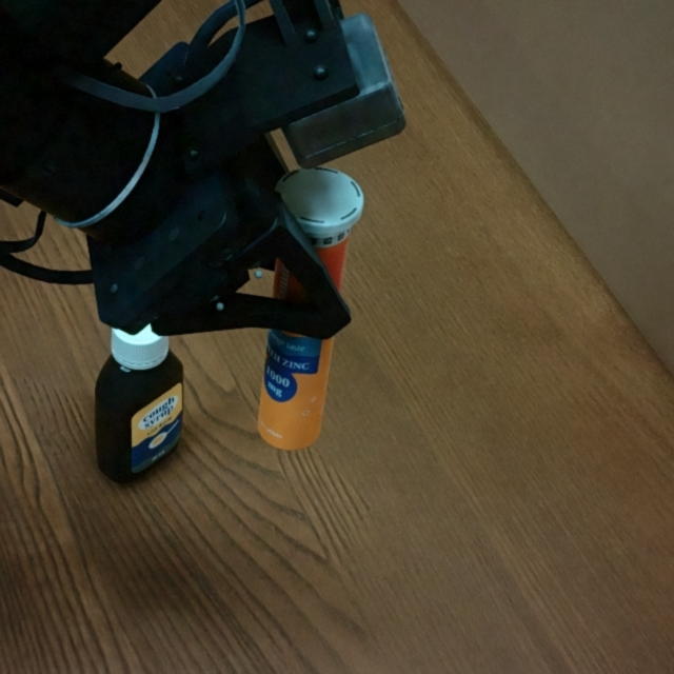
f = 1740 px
Compared with the point at x=196, y=655, is the orange container at x=285, y=422 closer to the camera? True or false?

true

What's the distance from my viewpoint to the dark brown bottle at x=140, y=410?

about 92.5 cm

Which has the larger distance to the camera, the point at x=239, y=340 or the point at x=321, y=648?

the point at x=239, y=340

What's the depth to the point at x=512, y=419?

about 102.8 cm

For this image, determine the depth of the point at x=52, y=334.

about 104.1 cm

Please compute the straight-line distance between the orange container at x=285, y=422 and the dark brown bottle at x=140, y=410.

about 20.3 cm

How much distance separates the camera from the point at x=577, y=165?

about 111.2 cm

